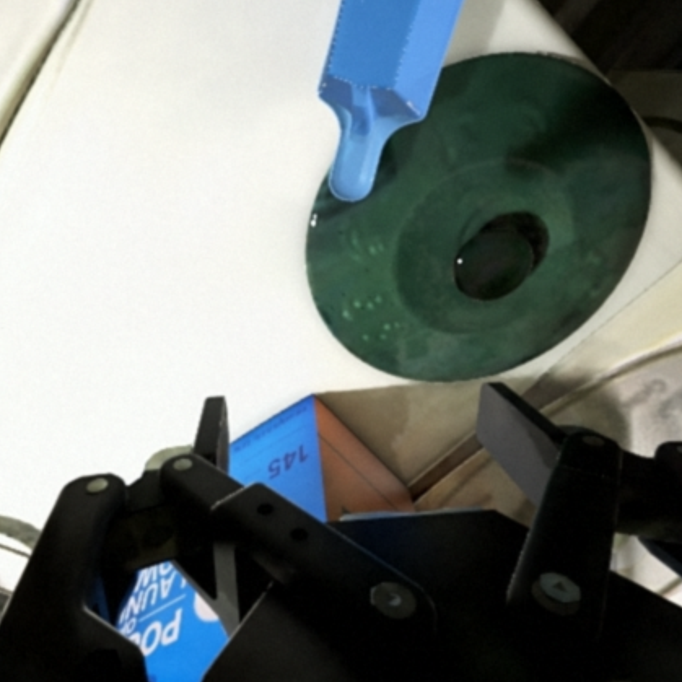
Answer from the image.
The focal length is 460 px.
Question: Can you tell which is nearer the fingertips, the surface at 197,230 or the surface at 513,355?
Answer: The surface at 197,230

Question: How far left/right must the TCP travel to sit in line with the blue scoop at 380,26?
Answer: 0.041 meters right

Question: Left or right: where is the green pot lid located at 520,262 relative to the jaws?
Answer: Right

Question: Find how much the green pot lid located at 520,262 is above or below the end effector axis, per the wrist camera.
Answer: 0.025 meters up

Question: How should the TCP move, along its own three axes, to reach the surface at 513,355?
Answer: 0.178 meters right, 0.061 meters down, 0.195 meters forward

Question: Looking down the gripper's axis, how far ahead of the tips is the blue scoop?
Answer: 0.151 meters

